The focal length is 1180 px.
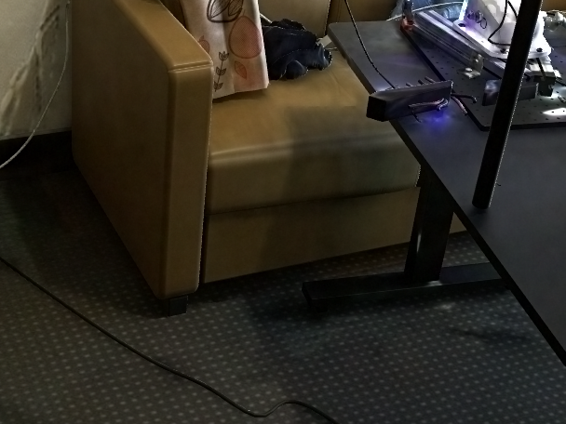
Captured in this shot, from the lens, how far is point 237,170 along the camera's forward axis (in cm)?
271.1

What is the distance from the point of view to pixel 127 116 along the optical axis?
2808 millimetres

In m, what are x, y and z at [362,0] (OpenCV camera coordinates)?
(0.216, -0.578, 3.251)

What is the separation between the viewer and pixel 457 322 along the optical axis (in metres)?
3.00

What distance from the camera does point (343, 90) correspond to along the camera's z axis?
295.6cm

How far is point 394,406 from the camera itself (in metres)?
2.71

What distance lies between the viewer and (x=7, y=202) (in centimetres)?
323.2

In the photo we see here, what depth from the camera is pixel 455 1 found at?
10.665 feet

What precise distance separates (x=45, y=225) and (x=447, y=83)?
129.6 centimetres

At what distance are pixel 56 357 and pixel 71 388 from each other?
4.40 inches

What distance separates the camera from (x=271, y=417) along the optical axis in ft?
8.66

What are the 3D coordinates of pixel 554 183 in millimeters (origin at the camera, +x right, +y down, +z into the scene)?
(493, -51, 2168)
